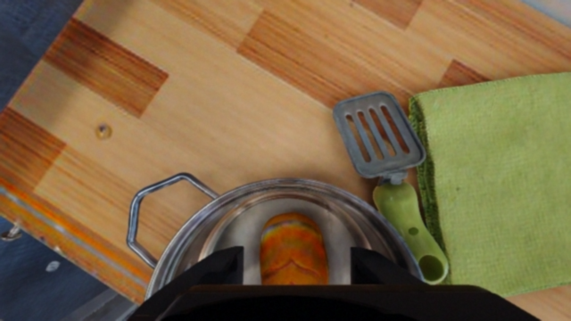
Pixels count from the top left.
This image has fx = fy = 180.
Query: Which is nearer to the camera, would you say: the point at 157,45 or the green handled utensil seen at 435,267? Return JSON.
Result: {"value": "green handled utensil seen at 435,267"}
Query: What distance is the point at 549,6 from the camera at in centimetres? Return JSON.
Result: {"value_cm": 10.1}
Query: Using depth, how far is the green handled utensil seen at 435,267 from the point at 171,80 in centimetres? Return JSON.
Result: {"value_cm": 15.9}
